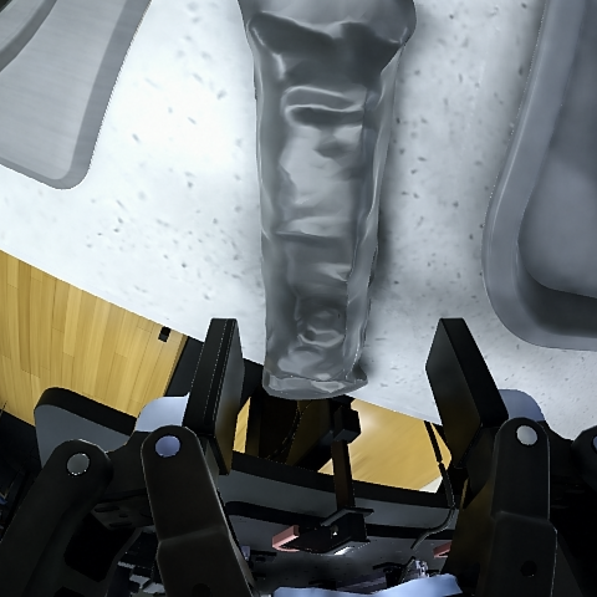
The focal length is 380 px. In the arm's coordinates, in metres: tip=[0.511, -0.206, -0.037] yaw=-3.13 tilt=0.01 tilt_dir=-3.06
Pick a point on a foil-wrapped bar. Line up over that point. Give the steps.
Foil-wrapped bar: at (341, 141)
Where the gripper would land: (334, 306)
Offset right in the picture ~ 0.000 m
Offset up in the picture ~ 0.053 m
Picture right, in the arm's axes = (cos(yaw), sin(yaw)) = (cos(-3.13), sin(-3.13)) = (-1.000, -0.012)
Picture up, in the arm's axes = (-sin(yaw), cos(yaw)) = (0.012, -1.000)
Move = offset right * picture right + offset up * picture up = 0.000 * (-1.000, -0.012) + 0.053 * (0.012, -1.000) = (0.001, -0.053) m
New position = tip + move = (0.511, -0.206) + (0.001, -0.053) = (0.512, -0.259) m
Distance to move = sqrt(0.001**2 + (-0.053)**2) = 0.053 m
Lined up before moving (within 0.02 m)? 0.053 >= 0.02, so no
